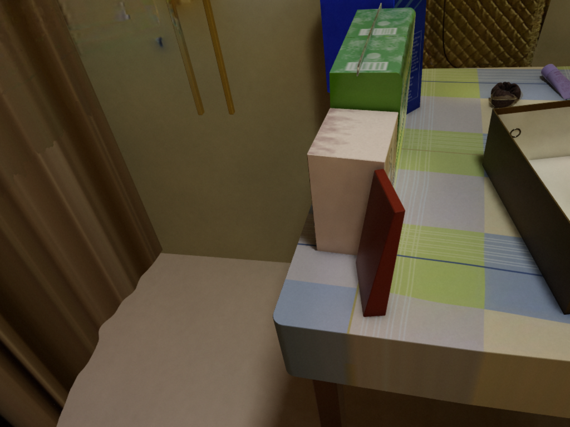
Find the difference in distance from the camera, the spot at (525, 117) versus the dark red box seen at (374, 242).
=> 7.5 in
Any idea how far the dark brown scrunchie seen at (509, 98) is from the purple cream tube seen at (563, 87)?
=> 5.6 in
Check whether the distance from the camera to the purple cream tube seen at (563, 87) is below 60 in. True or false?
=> true
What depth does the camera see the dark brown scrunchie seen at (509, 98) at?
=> 39.0 in
